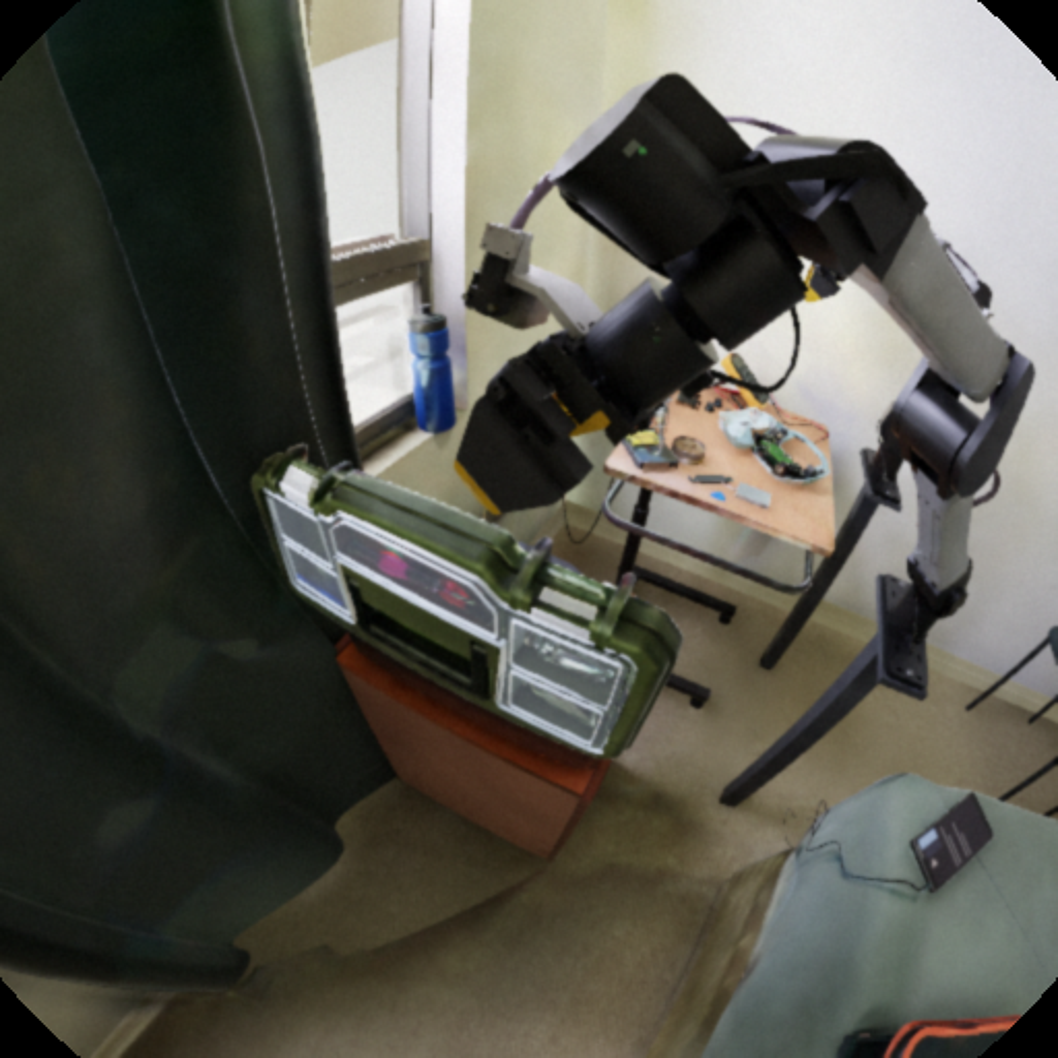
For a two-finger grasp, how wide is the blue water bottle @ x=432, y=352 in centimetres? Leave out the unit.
7.2
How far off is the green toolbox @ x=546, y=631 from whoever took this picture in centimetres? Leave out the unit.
31.1
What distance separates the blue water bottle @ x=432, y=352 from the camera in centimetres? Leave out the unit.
74.5
